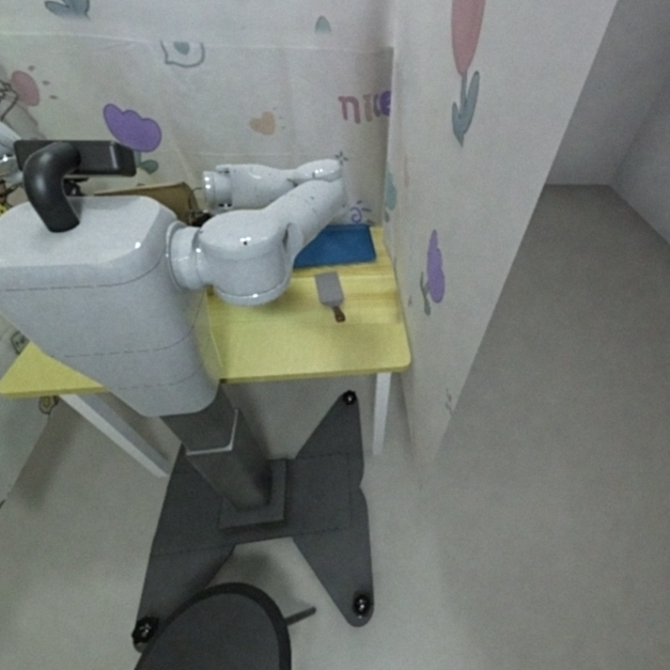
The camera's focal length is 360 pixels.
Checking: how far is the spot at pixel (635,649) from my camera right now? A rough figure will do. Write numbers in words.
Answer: four feet
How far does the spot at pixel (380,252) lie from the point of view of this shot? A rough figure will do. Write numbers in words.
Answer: four feet
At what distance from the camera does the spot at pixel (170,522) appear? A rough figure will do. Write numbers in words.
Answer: five feet
